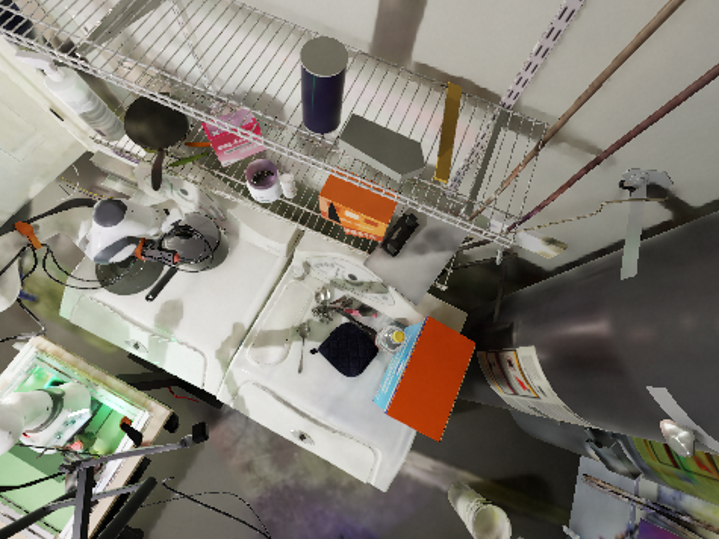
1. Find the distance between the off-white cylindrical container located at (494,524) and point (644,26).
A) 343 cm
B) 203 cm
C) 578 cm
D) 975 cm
B) 203 cm
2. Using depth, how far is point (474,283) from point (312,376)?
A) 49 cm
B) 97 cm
B) 97 cm
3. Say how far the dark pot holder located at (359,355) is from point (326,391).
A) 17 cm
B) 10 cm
A) 17 cm
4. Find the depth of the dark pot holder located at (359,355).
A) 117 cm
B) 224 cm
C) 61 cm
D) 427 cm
A) 117 cm
